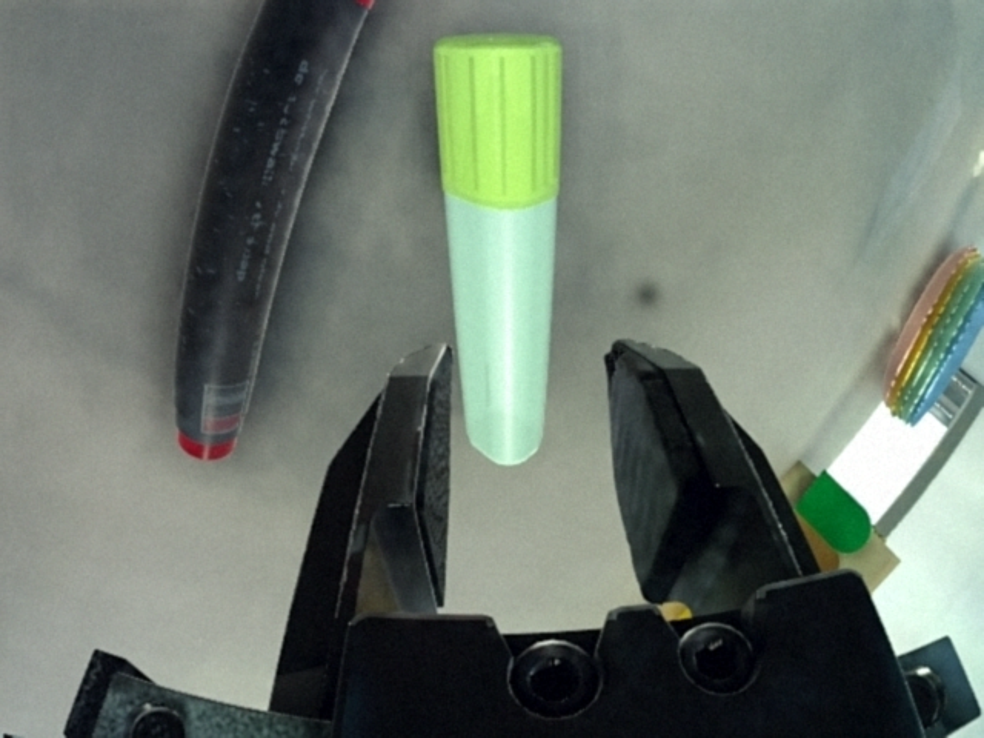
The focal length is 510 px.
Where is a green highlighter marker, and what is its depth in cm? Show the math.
Pixel: (492, 346)
Opposite edges: (457, 328), (550, 328)
Span in the image = 550 - 457 = 93 px
Physical span ~ 2.2 cm
Depth = focal length * physical span / span in the image = 510 * 2.2 / 93 = 12.1 cm
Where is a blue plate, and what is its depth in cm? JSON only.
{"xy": [943, 375], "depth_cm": 40.8}
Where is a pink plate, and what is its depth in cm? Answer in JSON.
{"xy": [910, 334], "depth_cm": 32.9}
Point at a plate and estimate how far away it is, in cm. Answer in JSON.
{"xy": [907, 385], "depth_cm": 34.0}
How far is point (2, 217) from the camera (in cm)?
6.2
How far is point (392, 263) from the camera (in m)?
0.11
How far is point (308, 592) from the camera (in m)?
0.05
